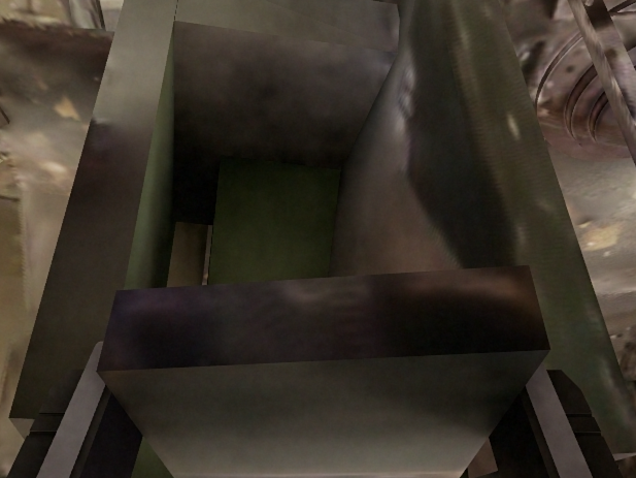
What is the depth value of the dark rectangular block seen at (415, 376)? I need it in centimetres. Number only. 9.8
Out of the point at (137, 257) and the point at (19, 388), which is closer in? point at (19, 388)
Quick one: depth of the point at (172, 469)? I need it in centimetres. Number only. 14.1
